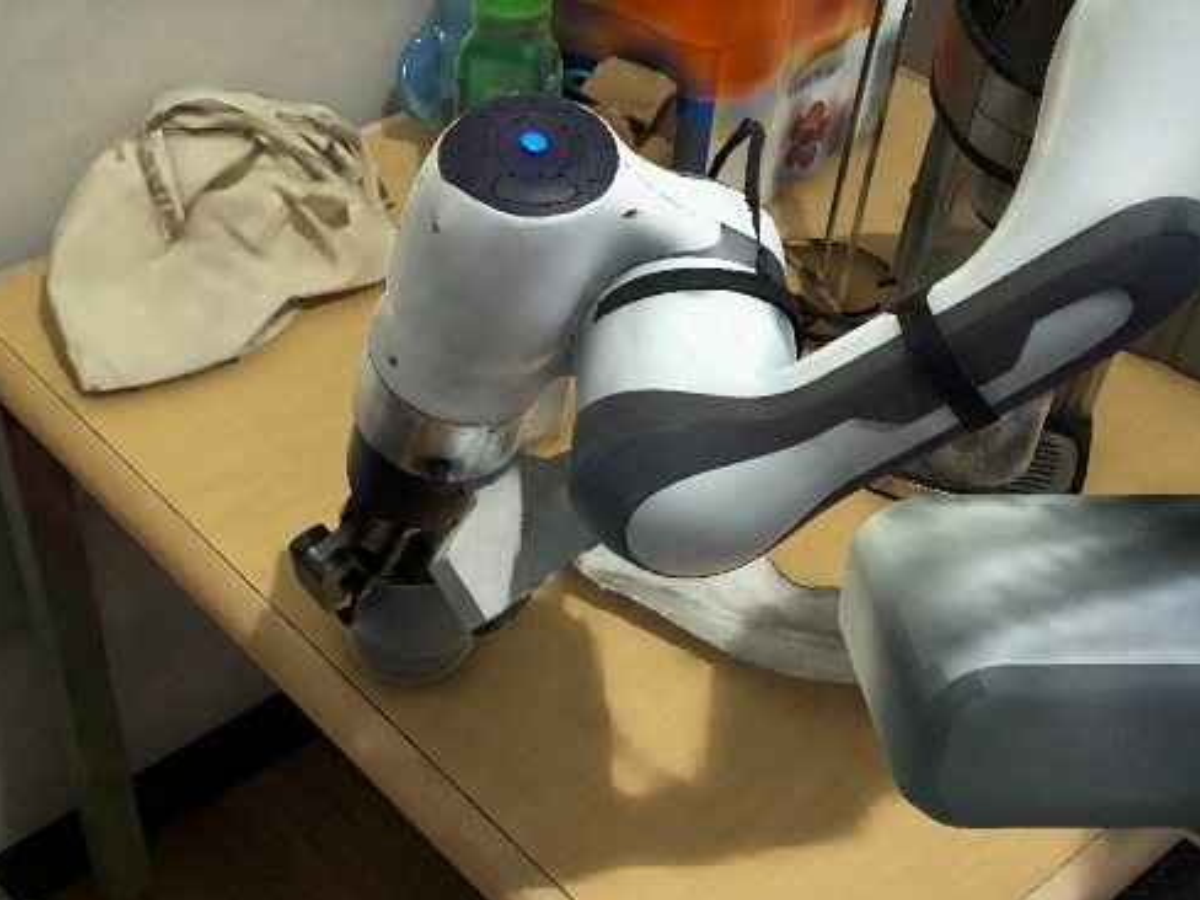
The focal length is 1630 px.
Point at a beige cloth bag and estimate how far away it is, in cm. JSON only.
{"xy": [126, 288], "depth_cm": 118.3}
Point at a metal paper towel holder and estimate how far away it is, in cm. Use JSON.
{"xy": [825, 252], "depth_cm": 126.1}
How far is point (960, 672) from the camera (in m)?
0.207
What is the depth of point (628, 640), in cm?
101.9
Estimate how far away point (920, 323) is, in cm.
59.7
